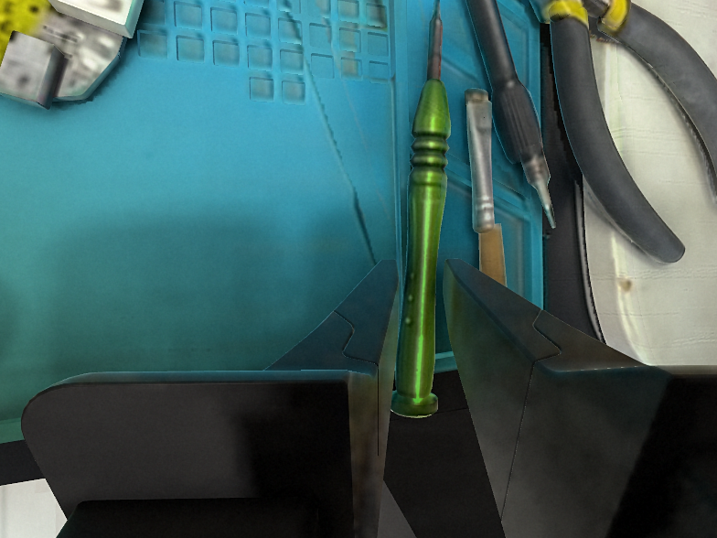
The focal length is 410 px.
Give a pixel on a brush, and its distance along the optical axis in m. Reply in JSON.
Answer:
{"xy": [476, 130], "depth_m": 0.112}

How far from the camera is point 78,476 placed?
0.042m

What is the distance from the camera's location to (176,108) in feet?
0.324

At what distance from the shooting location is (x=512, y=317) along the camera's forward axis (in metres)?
0.071

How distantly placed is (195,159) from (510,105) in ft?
0.286

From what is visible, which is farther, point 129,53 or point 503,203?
point 503,203

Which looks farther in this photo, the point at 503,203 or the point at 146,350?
the point at 503,203

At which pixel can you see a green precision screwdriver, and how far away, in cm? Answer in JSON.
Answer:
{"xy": [408, 386], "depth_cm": 10.9}

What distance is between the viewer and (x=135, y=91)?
0.096 m

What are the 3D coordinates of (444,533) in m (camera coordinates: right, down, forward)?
(0.040, 0.121, 0.196)

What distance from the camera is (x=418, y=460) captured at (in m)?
0.256

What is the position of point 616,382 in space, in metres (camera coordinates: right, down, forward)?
(0.026, 0.011, 0.041)

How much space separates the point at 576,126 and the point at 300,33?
0.082 meters

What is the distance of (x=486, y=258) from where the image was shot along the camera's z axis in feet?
0.382

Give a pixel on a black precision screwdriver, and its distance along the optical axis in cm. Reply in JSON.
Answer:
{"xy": [497, 56], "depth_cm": 11.1}

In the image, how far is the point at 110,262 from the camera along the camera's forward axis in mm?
99

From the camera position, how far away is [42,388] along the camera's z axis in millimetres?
98

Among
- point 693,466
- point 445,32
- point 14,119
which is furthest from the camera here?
point 445,32

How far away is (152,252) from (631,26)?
0.481 ft

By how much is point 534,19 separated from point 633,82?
0.121 ft
